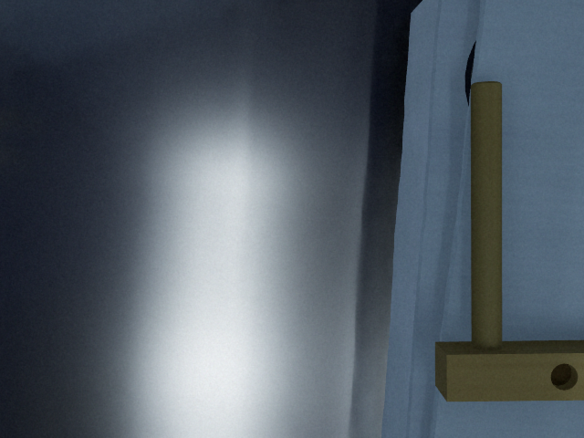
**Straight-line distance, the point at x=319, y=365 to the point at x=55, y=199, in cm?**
about 13.2 cm

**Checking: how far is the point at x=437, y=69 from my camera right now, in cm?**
about 23.8 cm

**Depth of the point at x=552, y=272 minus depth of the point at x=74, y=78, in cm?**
about -6.2 cm

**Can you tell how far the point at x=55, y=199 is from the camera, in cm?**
about 30.1 cm

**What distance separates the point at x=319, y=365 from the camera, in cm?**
about 30.7 cm

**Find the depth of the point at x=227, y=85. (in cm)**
about 29.7 cm

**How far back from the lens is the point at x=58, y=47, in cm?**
about 29.5 cm

